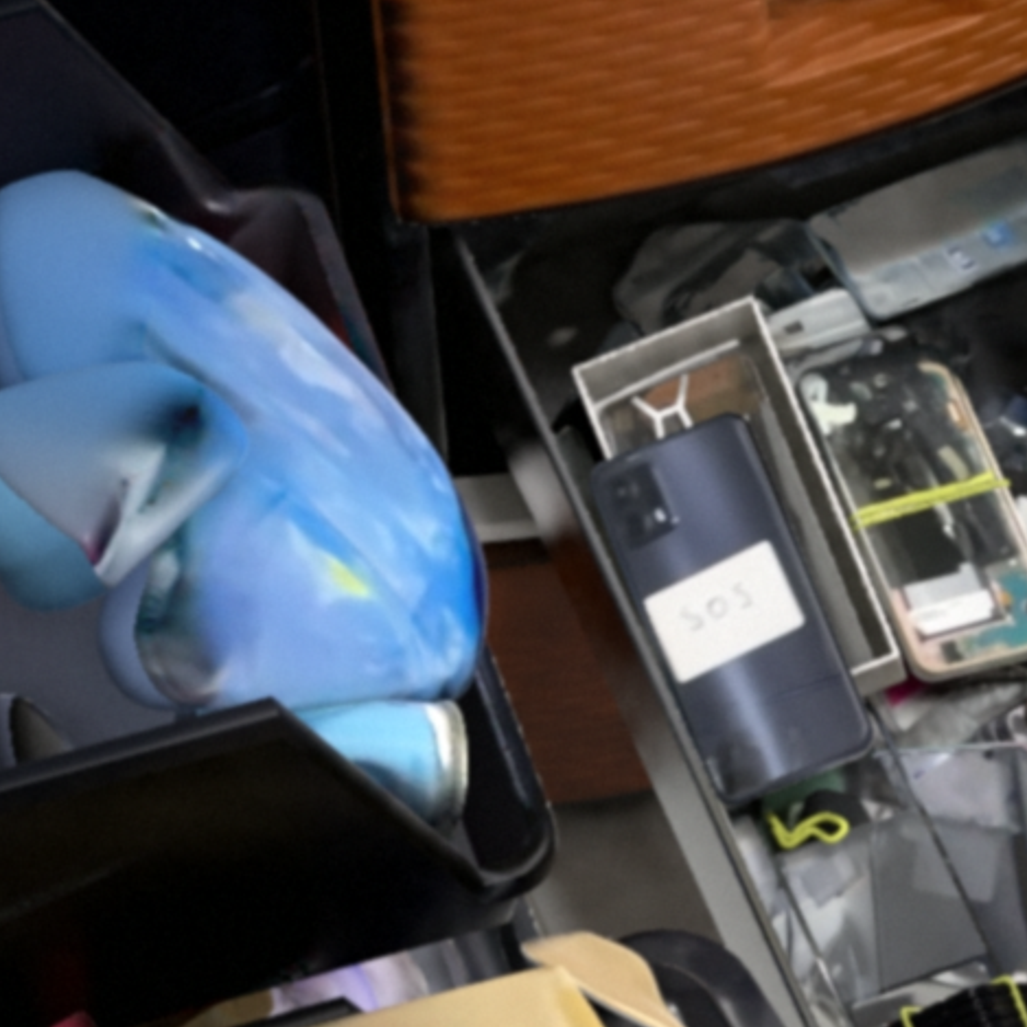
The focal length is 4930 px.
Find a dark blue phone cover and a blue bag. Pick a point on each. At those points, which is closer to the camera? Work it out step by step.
Dark blue phone cover: at (767, 631), depth ≈ 220.3 cm
Blue bag: at (351, 502), depth ≈ 195.7 cm
Comparison: 195.7 < 220.3
Closer: blue bag
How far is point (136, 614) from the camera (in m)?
1.906
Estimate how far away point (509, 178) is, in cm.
214.6
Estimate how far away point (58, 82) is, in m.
2.014
